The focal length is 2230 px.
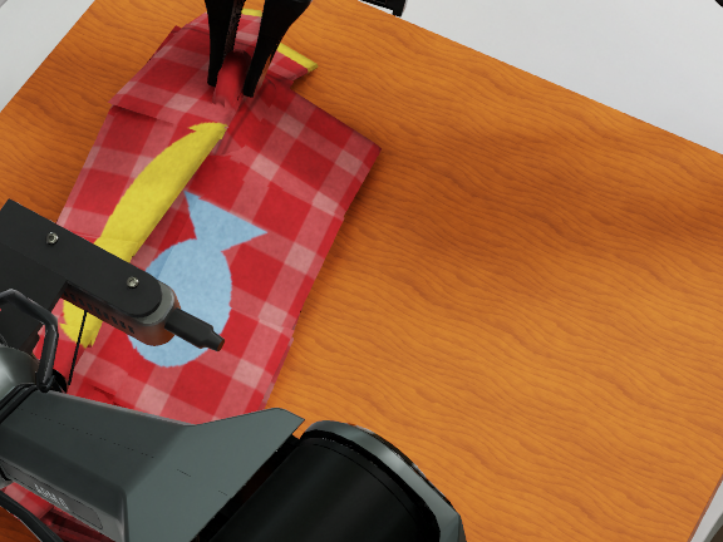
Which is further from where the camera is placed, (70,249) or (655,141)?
(655,141)

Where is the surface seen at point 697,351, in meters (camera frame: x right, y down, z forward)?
(0.188, 0.045, 1.250)

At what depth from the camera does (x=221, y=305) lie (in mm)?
1231

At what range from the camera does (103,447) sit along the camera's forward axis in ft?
2.58

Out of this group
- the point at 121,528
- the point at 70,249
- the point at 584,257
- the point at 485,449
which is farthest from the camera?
the point at 584,257

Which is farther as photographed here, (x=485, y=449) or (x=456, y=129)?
(x=456, y=129)

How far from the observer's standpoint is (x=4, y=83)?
4.821ft

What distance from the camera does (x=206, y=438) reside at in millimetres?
770

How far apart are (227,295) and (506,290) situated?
0.526 feet

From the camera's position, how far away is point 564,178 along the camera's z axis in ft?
4.33

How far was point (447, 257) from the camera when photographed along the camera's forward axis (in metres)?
1.28

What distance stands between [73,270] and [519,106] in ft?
1.36

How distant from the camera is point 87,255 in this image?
102.0 cm

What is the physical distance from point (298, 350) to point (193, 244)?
83 millimetres

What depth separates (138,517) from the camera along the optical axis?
2.463 ft

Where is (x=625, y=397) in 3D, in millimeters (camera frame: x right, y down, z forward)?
(145, 69, 1231)

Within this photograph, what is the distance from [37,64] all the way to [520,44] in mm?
324

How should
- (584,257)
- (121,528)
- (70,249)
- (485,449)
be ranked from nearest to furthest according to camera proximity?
(121,528), (70,249), (485,449), (584,257)

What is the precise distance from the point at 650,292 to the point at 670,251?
0.03m

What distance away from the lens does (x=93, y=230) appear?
1.24m

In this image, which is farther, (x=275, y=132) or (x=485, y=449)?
(x=275, y=132)

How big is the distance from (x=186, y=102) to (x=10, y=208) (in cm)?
25.1

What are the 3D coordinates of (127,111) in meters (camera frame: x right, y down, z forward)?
(-0.133, -0.091, 1.269)
